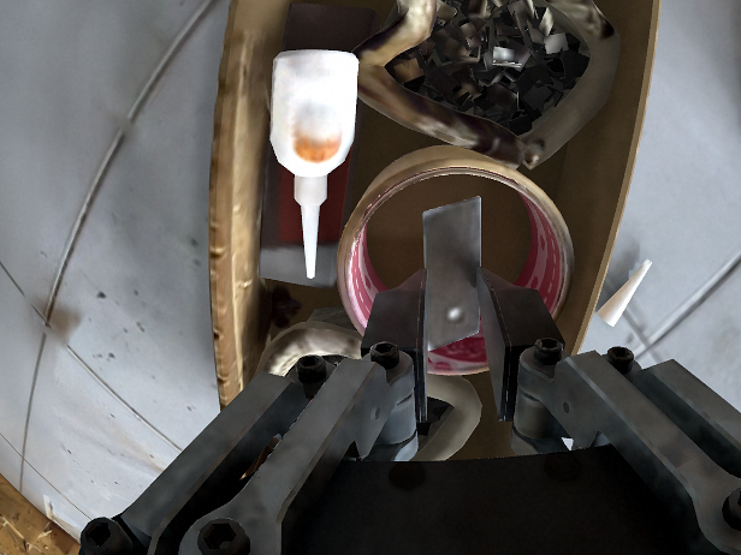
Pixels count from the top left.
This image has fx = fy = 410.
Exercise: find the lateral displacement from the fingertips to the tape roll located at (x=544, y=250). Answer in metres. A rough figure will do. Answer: 0.04 m to the right
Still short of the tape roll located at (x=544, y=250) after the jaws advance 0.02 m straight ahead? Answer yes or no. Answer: Yes
